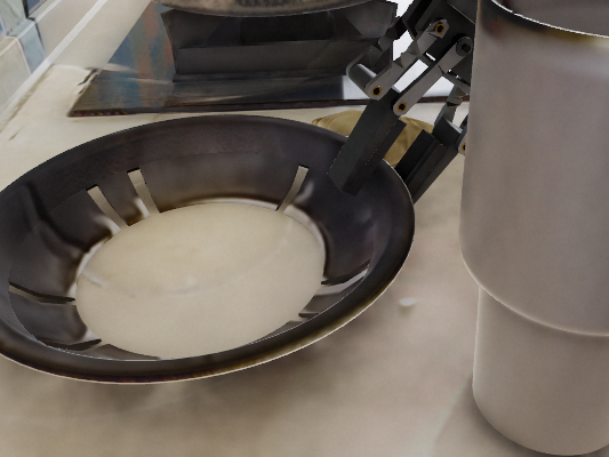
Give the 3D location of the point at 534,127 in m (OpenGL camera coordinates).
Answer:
(0.069, 0.030, -0.196)

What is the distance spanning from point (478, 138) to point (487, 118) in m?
0.011

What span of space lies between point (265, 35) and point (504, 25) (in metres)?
0.530

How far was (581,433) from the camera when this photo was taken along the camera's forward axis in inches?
10.82

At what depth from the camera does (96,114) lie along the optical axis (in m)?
0.608

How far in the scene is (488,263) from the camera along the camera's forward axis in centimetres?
23.7

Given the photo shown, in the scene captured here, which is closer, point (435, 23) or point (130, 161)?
point (435, 23)

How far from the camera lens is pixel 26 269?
1.296 ft

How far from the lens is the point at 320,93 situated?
610 millimetres

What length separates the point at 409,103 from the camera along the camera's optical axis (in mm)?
372

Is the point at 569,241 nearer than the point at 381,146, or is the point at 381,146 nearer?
the point at 569,241

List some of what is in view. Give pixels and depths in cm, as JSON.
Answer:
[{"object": "black pot stand ring", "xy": [40, 221], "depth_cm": 42.6}]

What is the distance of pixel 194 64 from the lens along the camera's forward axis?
2.112 ft

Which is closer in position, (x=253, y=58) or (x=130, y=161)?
(x=130, y=161)

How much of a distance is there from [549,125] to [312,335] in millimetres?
149

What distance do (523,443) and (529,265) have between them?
0.357ft

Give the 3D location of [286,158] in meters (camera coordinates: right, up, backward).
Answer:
(-0.013, 0.050, -0.474)

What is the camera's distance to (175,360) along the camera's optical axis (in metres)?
0.291
